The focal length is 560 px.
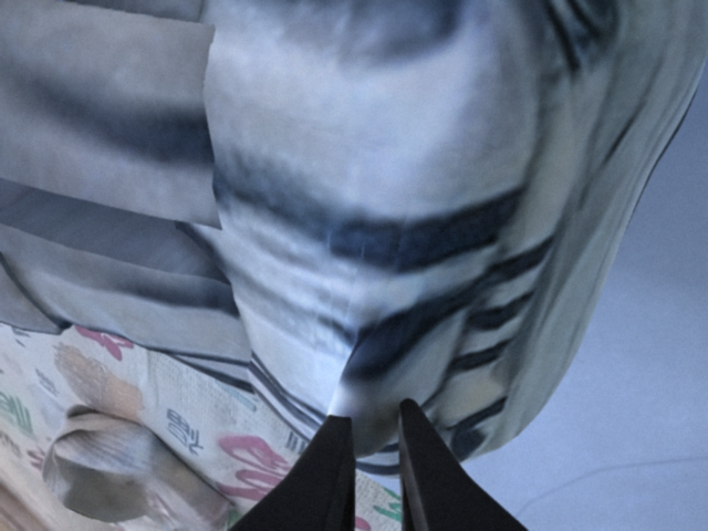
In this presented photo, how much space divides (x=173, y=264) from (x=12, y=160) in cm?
4.3

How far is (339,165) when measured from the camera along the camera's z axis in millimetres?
92

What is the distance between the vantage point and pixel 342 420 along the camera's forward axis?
100mm

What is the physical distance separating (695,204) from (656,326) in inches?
2.63

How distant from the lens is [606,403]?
301 millimetres

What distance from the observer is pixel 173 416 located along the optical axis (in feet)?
2.121

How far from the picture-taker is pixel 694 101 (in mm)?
202

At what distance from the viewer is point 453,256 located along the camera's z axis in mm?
98

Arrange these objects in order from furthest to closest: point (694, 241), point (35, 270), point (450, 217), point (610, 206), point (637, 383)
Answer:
1. point (637, 383)
2. point (694, 241)
3. point (35, 270)
4. point (610, 206)
5. point (450, 217)

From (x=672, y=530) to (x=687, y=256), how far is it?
0.635 feet

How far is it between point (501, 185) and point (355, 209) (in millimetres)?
24

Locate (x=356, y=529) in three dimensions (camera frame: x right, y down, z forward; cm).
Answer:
(0.3, 27.6, 58.7)

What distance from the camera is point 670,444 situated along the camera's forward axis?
0.292 m

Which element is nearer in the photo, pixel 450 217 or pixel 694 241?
pixel 450 217

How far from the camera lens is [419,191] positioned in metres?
0.089

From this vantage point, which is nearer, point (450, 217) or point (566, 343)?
point (450, 217)

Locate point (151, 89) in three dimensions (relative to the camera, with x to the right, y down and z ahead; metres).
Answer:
(-0.039, -0.034, 0.109)
